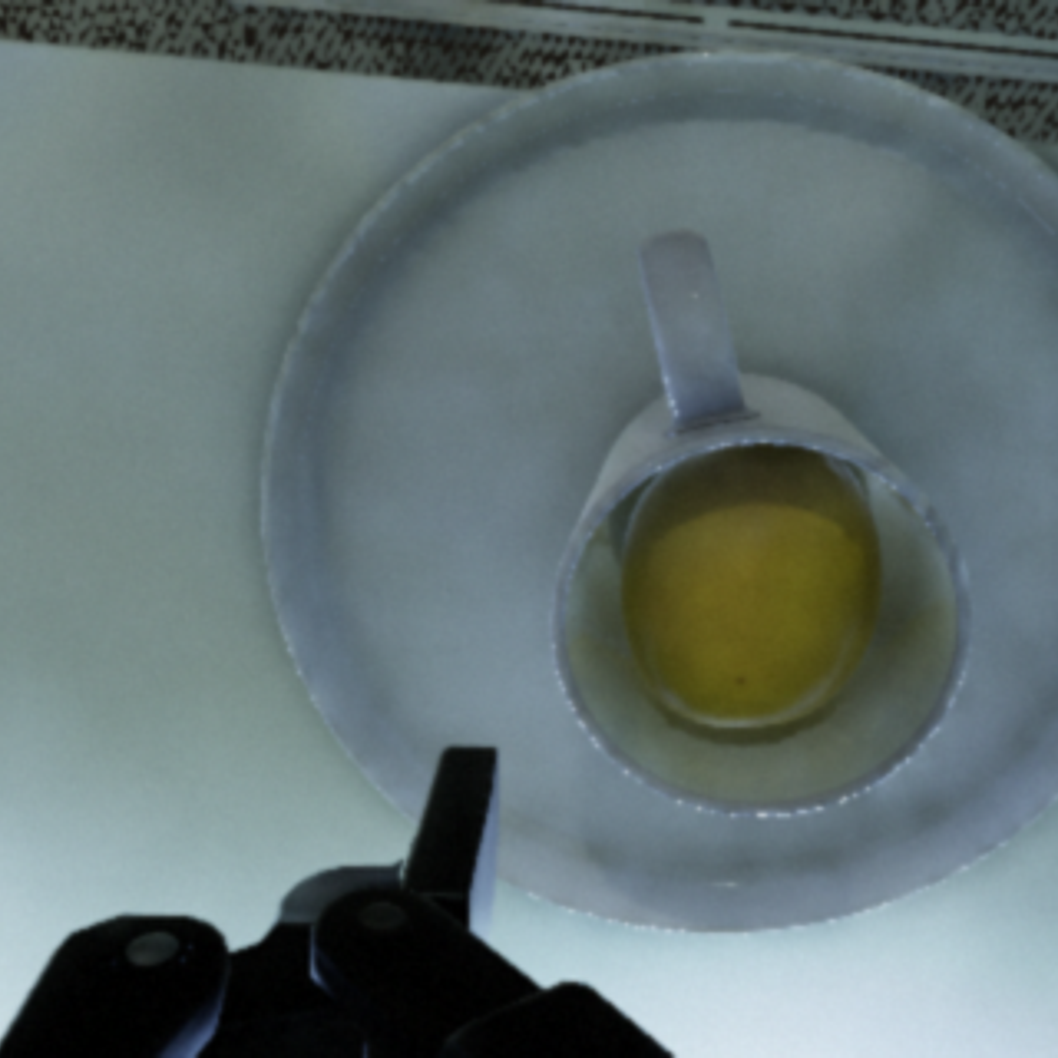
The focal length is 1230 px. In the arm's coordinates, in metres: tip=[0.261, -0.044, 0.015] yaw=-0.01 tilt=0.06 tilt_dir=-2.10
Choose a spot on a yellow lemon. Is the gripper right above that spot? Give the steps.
Yellow lemon: pixel (705, 593)
Going straight down, the gripper lands at: (749, 535)
Offset right in the picture ≈ -0.009 m
Offset up in the picture ≈ -0.013 m
Picture right, in the arm's axes = (cos(yaw), sin(yaw)) = (cos(-0.01), sin(-0.01)) = (1.000, -0.010)
Picture up, in the arm's axes = (-sin(yaw), cos(yaw)) = (0.010, 1.000)
Move = offset right × picture right + offset up × picture up = -0.009 × (1.000, -0.010) + (-0.013) × (0.010, 1.000) = (-0.009, -0.013) m
New position = tip + move = (0.261, -0.044) + (-0.009, -0.013) = (0.252, -0.057) m
Length of the move = √((-0.009)² + (-0.013)²) = 0.016 m
Lined up (within 0.02 m)? 0.016 < 0.02, so yes
